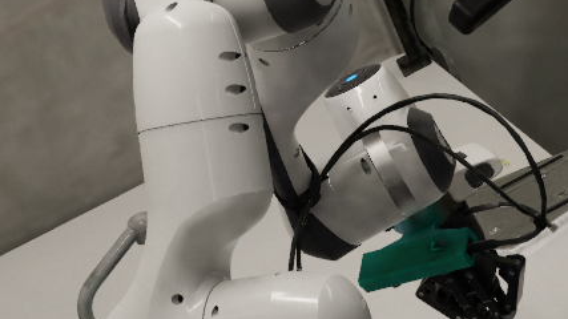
Operator: Is the surface at (x=322, y=270) more than 8 m from where the picture was taken?
a: Yes
b: No
Robot: b
Operator: Tell me the distance from the viewpoint to the grey toy faucet seen at (x=132, y=234).
a: 3.27 m
b: 5.27 m
Robot: a
Operator: Say whether the surface at (x=287, y=19) is located less than 4 m from the camera that shot this.
a: Yes
b: No
Robot: a
